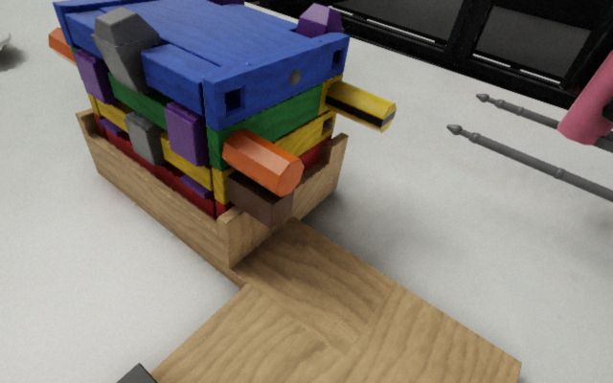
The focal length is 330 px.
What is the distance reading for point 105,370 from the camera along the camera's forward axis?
105mm

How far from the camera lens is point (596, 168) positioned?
233mm

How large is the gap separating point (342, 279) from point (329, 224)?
0.038 metres

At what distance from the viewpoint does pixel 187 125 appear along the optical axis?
0.098 meters

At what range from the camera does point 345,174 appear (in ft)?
0.638

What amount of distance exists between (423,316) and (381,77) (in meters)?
0.246

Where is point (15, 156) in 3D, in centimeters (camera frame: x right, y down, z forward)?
(-15.2, -1.8, 17.3)

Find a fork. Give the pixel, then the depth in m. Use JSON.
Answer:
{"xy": [579, 130], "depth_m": 0.152}

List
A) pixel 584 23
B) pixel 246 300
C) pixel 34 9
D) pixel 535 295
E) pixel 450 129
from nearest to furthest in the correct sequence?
pixel 246 300, pixel 535 295, pixel 450 129, pixel 34 9, pixel 584 23

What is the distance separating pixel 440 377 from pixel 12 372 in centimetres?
13.3

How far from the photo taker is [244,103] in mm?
98

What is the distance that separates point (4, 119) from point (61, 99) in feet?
0.112

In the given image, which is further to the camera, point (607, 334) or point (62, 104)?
point (62, 104)

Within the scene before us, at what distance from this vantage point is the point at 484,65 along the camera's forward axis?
1.395ft

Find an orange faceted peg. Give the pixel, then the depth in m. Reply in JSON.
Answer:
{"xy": [256, 166], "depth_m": 0.094}

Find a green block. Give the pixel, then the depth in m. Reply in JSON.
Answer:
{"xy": [304, 102], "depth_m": 0.125}

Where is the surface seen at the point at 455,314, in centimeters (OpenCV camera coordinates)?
(6.0, 5.0, 13.4)

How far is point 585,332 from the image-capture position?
13.5 cm

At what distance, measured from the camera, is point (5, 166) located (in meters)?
0.167

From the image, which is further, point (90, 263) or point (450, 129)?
point (450, 129)
